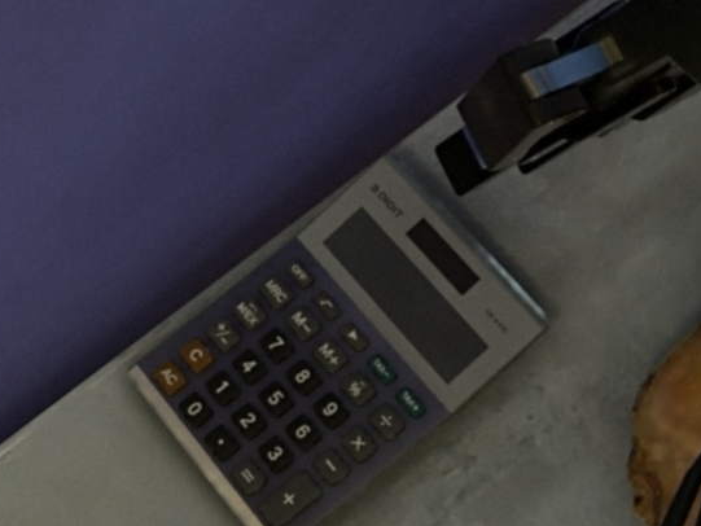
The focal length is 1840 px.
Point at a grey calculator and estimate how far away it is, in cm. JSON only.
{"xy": [430, 336], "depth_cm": 72.3}
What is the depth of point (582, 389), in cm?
72.1
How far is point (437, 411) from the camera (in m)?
0.714
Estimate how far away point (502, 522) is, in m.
0.705
